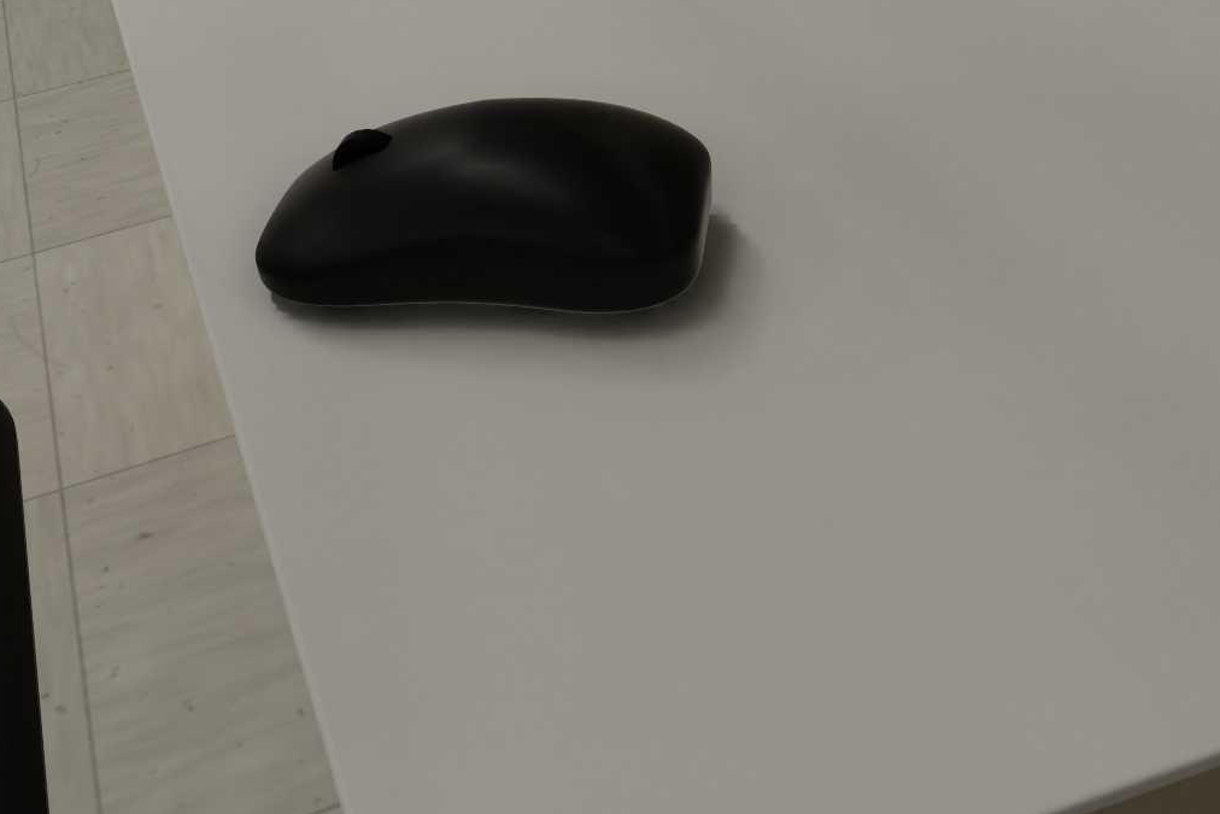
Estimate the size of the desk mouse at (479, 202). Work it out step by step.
True size: about 10.6 cm
Endpoints: (282, 197), (709, 209)
Size in pixels = sqrt((709 - 282)^2 + (209 - 197)^2) = 427 px
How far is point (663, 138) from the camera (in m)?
0.31
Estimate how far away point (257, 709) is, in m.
1.06
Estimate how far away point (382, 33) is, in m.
0.43
